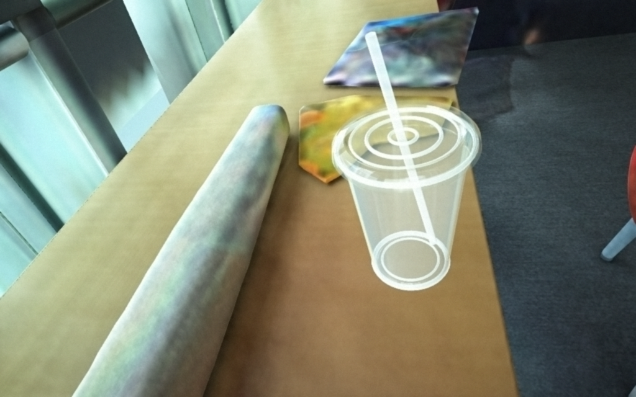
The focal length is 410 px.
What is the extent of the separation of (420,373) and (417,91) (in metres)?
0.408

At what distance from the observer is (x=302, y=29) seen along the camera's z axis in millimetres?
882

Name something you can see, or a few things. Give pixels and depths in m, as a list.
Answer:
- long tube (193, 291): 0.299 m
- drinking straw (391, 101): 0.245 m

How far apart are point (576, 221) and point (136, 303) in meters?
1.313

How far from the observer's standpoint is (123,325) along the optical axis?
277 millimetres

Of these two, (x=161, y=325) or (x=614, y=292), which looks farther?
(x=614, y=292)

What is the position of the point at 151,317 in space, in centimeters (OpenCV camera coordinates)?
(-11.3, 8.1, 27.9)

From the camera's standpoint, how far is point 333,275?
347 millimetres

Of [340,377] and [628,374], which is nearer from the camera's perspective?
[340,377]

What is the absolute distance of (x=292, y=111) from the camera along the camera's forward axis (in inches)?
23.41

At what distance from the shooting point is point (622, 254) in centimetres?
112.3

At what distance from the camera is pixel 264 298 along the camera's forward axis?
13.47 inches

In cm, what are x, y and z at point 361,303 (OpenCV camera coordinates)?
(3.4, 8.2, 32.1)

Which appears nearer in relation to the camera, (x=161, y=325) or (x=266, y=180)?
(x=161, y=325)

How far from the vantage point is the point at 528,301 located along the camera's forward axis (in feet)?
3.495

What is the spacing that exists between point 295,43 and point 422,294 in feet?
2.126

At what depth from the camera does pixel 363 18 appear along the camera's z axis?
86.2 centimetres

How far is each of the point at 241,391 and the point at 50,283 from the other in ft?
0.809
